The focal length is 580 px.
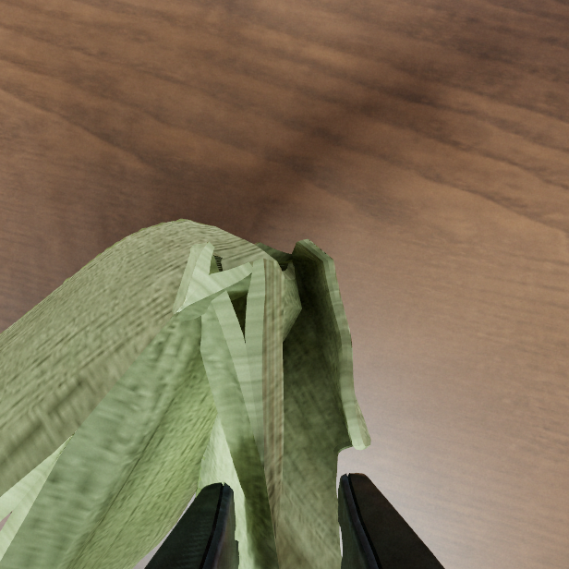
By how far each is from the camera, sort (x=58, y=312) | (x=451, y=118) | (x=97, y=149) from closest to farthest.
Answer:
1. (x=58, y=312)
2. (x=451, y=118)
3. (x=97, y=149)

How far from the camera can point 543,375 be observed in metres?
0.228

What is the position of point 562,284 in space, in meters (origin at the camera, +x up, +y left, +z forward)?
(0.000, -0.106, 0.223)

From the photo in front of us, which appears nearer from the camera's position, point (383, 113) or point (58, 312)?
point (58, 312)

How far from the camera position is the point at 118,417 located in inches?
3.38

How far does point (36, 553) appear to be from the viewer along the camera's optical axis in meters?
0.085

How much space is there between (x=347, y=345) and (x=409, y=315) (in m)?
0.116

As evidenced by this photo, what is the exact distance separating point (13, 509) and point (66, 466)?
0.40 inches

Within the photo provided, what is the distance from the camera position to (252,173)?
0.237m

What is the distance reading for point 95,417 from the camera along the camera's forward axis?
8.4 cm

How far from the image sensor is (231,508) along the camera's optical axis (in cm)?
8.9

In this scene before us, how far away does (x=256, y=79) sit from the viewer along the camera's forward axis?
232mm

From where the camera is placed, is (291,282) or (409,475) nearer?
(291,282)

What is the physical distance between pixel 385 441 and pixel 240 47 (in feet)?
0.558

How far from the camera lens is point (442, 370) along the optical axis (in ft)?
0.768

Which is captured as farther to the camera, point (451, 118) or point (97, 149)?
point (97, 149)

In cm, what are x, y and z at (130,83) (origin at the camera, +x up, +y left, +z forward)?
(8.3, 6.3, 24.1)

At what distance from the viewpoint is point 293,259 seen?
145mm

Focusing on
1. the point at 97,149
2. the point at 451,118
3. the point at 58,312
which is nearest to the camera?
the point at 58,312

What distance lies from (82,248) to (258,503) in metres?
0.186

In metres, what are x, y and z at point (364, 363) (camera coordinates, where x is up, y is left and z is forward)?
(-0.032, -0.033, 0.239)

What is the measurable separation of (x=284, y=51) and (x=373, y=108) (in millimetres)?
42

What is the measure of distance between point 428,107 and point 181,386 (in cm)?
16.9
